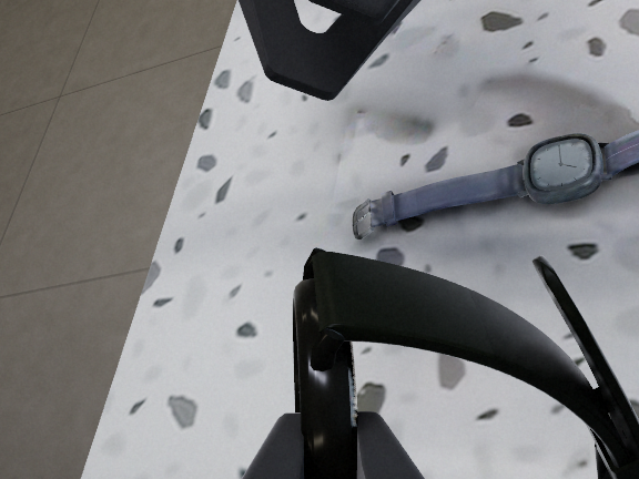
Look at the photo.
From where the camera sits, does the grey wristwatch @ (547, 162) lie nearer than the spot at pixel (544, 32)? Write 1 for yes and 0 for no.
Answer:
1
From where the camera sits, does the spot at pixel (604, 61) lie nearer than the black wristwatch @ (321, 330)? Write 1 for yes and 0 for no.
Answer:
0
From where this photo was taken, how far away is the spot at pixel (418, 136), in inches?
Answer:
The spot at pixel (418, 136) sits about 16.7 in away.
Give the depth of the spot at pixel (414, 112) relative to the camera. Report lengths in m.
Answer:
Roughly 0.435 m from the viewpoint.
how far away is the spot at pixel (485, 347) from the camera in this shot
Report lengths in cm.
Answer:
That's 10.8 cm.
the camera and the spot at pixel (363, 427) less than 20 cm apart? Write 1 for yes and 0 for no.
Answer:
1
